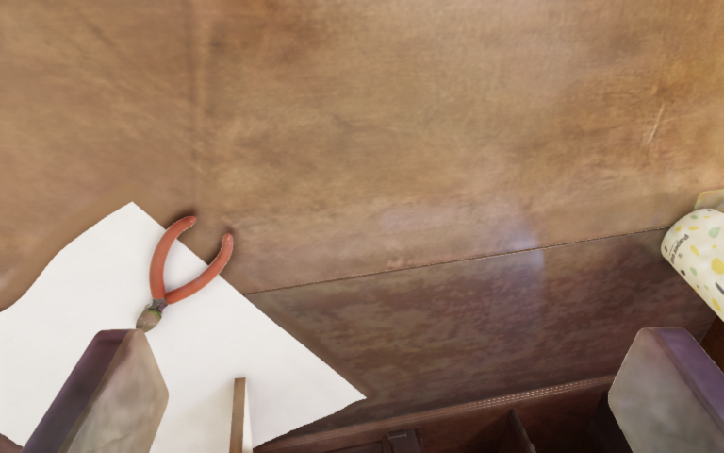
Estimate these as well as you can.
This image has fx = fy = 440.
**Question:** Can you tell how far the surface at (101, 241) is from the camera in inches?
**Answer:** around 12.3 inches

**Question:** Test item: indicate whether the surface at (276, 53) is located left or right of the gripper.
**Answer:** left

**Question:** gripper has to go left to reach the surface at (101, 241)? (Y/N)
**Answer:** Y

